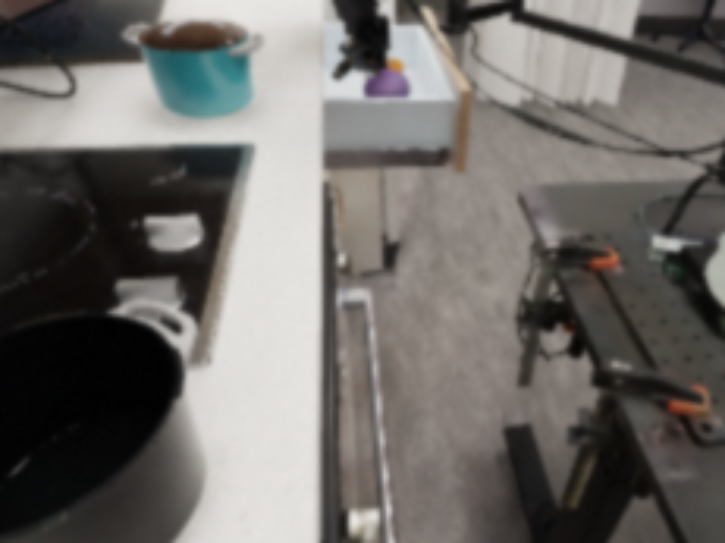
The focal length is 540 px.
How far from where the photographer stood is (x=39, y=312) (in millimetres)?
422

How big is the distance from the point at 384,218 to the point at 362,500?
775 mm

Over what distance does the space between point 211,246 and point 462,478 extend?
3.173 ft

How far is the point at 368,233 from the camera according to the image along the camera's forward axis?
64.62 inches

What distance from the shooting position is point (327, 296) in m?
0.623

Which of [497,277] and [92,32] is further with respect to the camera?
[497,277]

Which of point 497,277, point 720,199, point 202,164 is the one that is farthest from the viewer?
point 497,277

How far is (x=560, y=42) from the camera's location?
2405mm

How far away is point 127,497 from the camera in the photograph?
0.248m

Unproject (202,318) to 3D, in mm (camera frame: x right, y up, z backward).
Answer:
(-104, -31, -408)

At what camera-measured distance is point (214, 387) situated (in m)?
0.367

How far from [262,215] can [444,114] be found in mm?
472

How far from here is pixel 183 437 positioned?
0.908ft

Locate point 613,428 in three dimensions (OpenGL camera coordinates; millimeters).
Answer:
(256, -156, -506)

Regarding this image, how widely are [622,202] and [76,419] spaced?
68.5 centimetres

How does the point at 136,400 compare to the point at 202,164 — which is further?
the point at 202,164

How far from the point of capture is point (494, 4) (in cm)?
83.6
